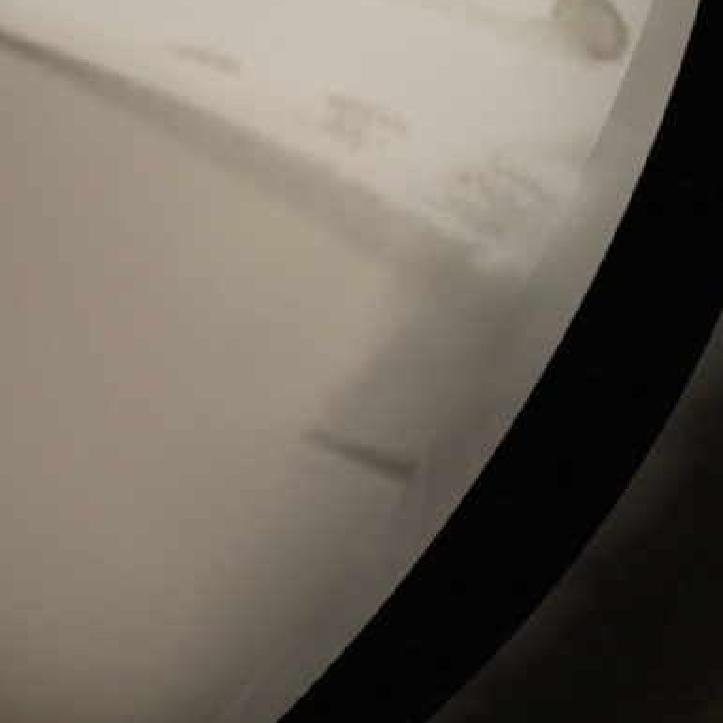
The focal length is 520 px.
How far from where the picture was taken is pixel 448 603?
0.244 ft

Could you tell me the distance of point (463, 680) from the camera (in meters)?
0.080

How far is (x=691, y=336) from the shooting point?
0.226 ft

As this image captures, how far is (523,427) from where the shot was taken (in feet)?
0.225

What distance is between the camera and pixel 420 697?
8.0 cm

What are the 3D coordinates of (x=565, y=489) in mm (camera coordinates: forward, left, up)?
(72, -30, -19)

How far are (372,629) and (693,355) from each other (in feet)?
0.209

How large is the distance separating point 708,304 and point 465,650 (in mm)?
66

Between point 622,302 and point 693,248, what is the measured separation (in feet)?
0.052

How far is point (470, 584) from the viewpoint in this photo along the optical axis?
74mm

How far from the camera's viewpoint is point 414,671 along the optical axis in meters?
0.078

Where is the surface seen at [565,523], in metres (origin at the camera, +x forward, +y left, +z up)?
(0.073, -0.031, -0.025)

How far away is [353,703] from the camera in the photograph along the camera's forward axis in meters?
0.078

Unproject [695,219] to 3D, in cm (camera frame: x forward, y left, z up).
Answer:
(6.5, -5.0, 1.9)

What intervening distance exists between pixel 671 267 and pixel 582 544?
4.3 centimetres

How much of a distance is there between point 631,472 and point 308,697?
0.063 m

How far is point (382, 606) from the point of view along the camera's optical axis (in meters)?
0.073

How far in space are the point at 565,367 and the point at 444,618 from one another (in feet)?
0.138
